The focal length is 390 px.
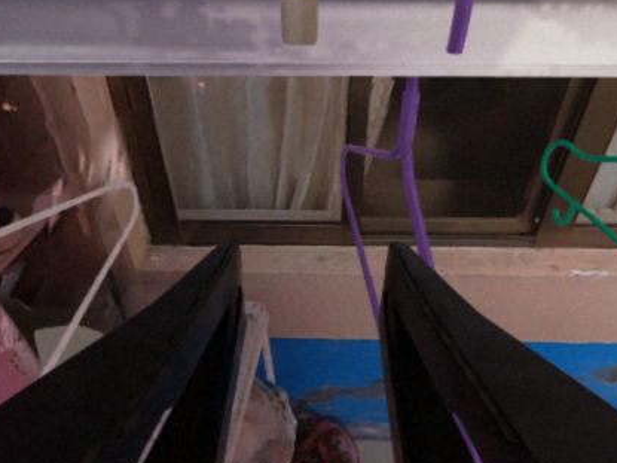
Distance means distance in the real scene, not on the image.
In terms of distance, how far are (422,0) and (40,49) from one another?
15.8cm

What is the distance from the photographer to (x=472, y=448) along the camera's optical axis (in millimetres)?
139

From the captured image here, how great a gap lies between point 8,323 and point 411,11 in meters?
0.647

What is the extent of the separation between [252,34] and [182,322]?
133 millimetres

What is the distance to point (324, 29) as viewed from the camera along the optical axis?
0.154 meters

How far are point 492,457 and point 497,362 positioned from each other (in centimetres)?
1.2

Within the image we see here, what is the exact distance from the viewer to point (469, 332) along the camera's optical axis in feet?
0.203

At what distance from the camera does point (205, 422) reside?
84mm

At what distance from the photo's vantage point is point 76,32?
0.156 metres

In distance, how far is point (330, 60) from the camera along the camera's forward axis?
6.36 inches

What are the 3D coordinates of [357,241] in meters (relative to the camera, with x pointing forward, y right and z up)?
(0.347, 0.046, -0.006)

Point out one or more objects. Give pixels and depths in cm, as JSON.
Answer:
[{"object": "purple plastic hanger", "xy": [411, 195], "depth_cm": 18.7}]

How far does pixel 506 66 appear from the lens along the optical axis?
0.525 feet

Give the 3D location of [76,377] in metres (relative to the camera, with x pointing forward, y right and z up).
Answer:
(0.051, -0.028, -0.017)

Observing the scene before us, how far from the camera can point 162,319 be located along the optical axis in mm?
64
